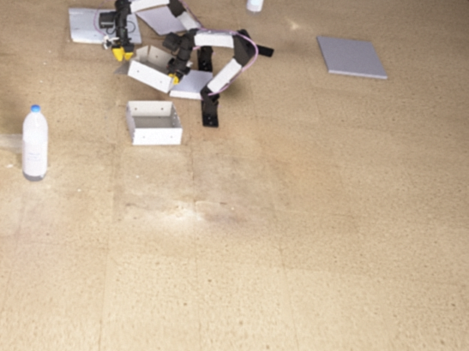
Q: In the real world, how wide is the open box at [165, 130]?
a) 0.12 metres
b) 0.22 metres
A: b)
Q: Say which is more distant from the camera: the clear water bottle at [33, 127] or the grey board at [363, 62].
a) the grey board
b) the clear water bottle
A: a)
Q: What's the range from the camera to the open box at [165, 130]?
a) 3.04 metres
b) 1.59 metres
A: a)
